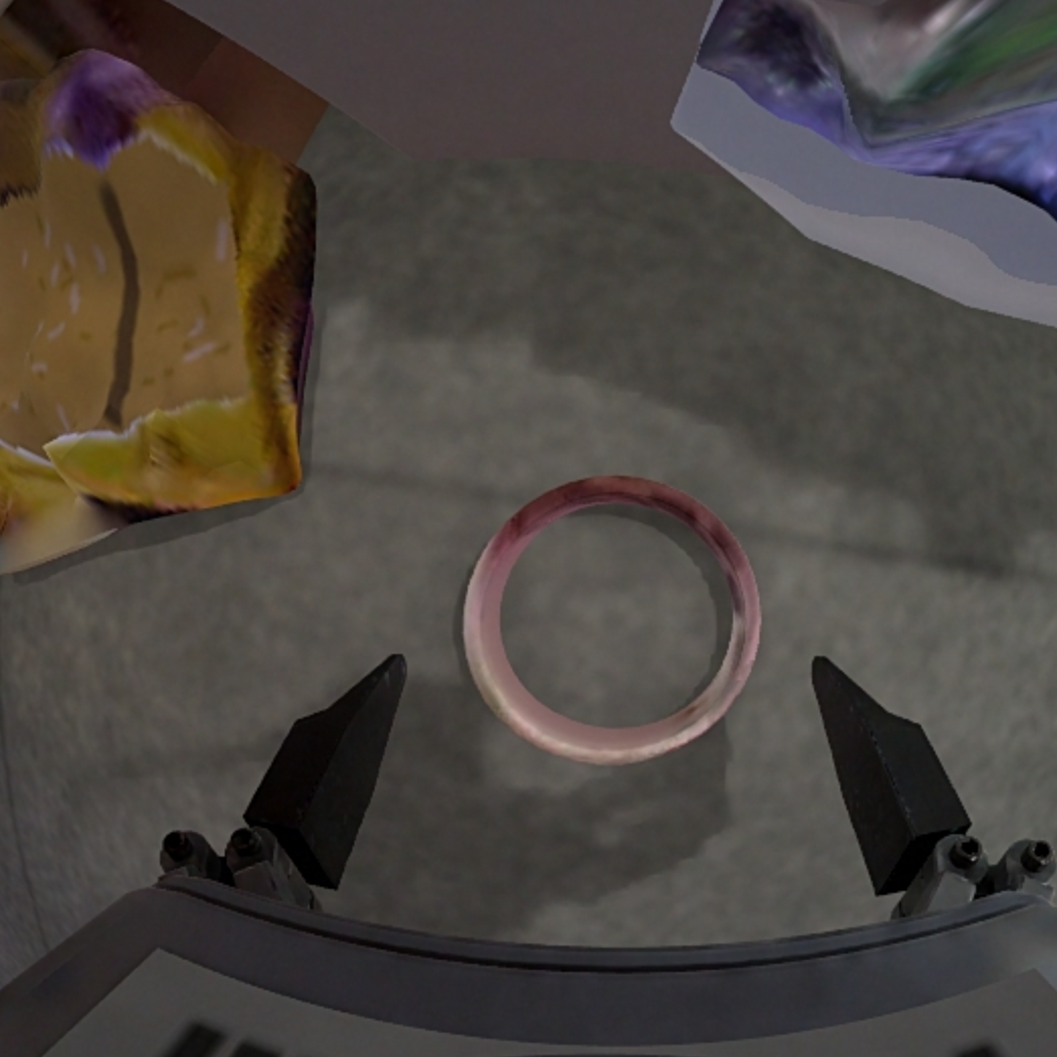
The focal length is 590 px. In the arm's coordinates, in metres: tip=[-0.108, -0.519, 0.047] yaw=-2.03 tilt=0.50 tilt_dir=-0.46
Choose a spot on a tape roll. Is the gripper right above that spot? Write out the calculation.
Tape roll: pixel (489, 572)
Going straight down, the gripper lands at: (609, 626)
Error right in the image ≈ -0.031 m
Error up in the image ≈ 0.017 m
Image right, in the arm's axes = (cos(yaw), sin(yaw)) = (cos(-2.03), sin(-2.03)) = (-0.443, -0.896)
Image up, in the arm's axes = (-sin(yaw), cos(yaw)) = (0.896, -0.443)
Move = error right × image right + error up × image up = -0.031 × (-0.443, -0.896) + 0.017 × (0.896, -0.443) = (0.029, 0.020) m
Goal = tip + move = (-0.108, -0.519) + (0.029, 0.020) = (-0.079, -0.499) m
Distance to move = √(0.029² + 0.020²) = 0.035 m
Lined up (within 0.02 m)? 0.035 ≥ 0.02, so no
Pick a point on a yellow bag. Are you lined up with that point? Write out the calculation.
Yellow bag: pixel (191, 312)
Going straight down, the gripper lands at: (609, 626)
Error right in the image ≈ -0.123 m
Error up in the image ≈ 0.090 m
Image right, in the arm's axes = (cos(yaw), sin(yaw)) = (cos(-2.03), sin(-2.03)) = (-0.443, -0.896)
Image up, in the arm's axes = (-sin(yaw), cos(yaw)) = (0.896, -0.443)
Move = error right × image right + error up × image up = -0.123 × (-0.443, -0.896) + 0.090 × (0.896, -0.443) = (0.135, 0.070) m
Goal = tip + move = (-0.108, -0.519) + (0.135, 0.070) = (0.027, -0.449) m
Distance to move = √(0.135² + 0.070²) = 0.152 m
Lined up (within 0.02 m)? 0.152 ≥ 0.02, so no
